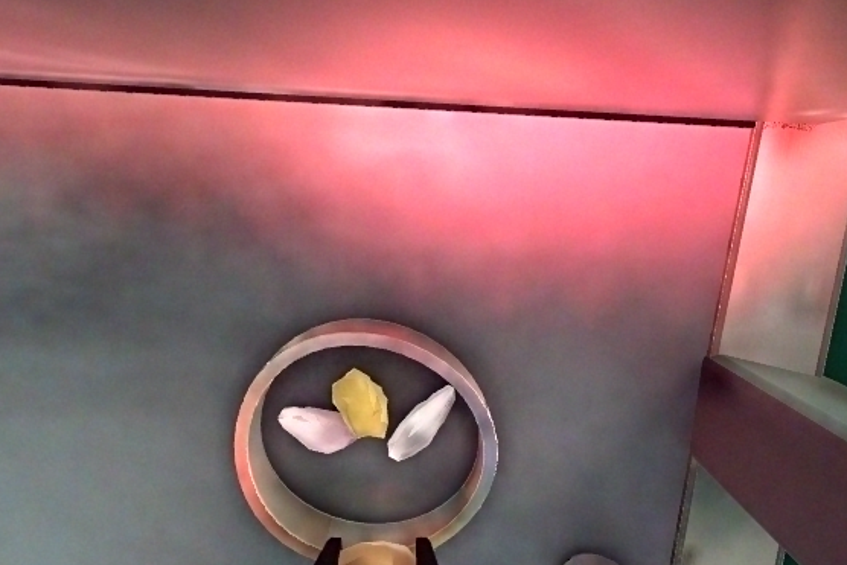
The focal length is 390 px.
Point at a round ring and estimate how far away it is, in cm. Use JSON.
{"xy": [262, 483], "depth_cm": 13.3}
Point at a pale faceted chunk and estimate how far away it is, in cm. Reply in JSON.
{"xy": [332, 433], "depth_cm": 13.3}
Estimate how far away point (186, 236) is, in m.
0.13
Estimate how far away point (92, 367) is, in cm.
13.7
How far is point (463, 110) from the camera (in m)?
0.12
